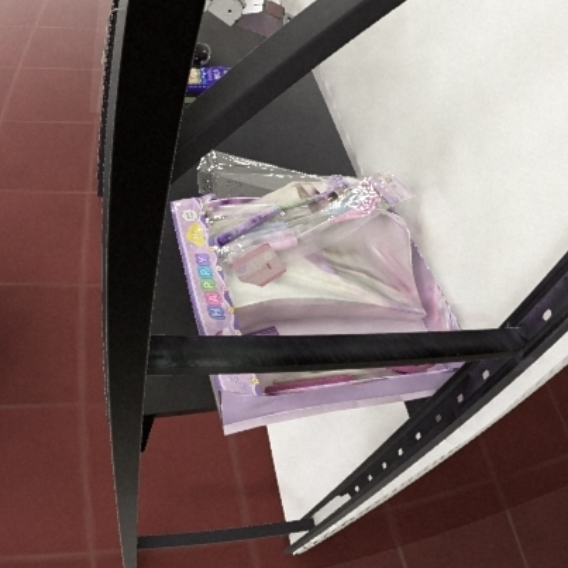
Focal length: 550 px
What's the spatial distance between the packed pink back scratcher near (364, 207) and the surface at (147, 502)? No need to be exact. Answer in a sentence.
Measured in 3D, the distance from the packed pink back scratcher near (364, 207) to the surface at (147, 502) is 93 centimetres.
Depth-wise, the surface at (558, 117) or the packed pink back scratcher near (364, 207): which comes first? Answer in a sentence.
For the surface at (558, 117) versus the packed pink back scratcher near (364, 207), closer to the camera is the surface at (558, 117).
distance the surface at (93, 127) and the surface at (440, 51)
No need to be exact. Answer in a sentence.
distance from the surface at (93, 127) to the surface at (440, 51) is roughly 158 centimetres
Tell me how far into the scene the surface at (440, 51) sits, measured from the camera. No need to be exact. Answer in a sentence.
From where the picture was taken, the surface at (440, 51) is about 69 centimetres away.
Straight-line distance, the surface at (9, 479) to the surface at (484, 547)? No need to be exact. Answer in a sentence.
Measured in 3D, the distance from the surface at (9, 479) to the surface at (484, 547) is 124 centimetres.
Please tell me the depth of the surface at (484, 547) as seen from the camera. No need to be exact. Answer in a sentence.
Measured from the camera, the surface at (484, 547) is 134 centimetres away.
